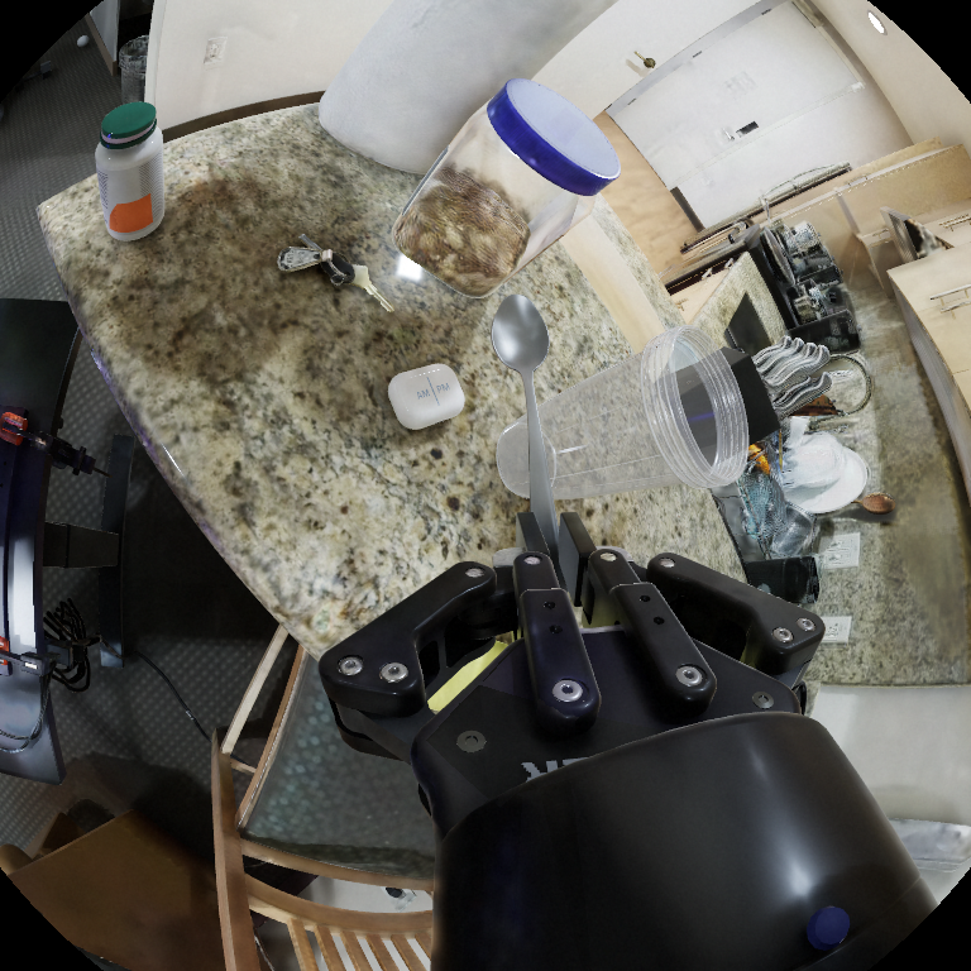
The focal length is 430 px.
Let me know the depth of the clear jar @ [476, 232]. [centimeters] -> 29.4 cm
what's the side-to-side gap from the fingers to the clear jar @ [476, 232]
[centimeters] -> 2.7 cm left
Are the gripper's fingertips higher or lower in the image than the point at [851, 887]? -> higher
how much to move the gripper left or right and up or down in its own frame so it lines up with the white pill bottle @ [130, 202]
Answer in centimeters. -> 26.8 cm left, 20.2 cm up
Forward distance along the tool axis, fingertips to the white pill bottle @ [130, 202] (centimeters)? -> 8.1 cm
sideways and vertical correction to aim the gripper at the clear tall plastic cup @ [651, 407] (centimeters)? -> 6.5 cm right, 4.4 cm up
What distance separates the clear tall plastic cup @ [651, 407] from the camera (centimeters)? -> 21.3 cm
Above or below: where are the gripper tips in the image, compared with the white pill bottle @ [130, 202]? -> below
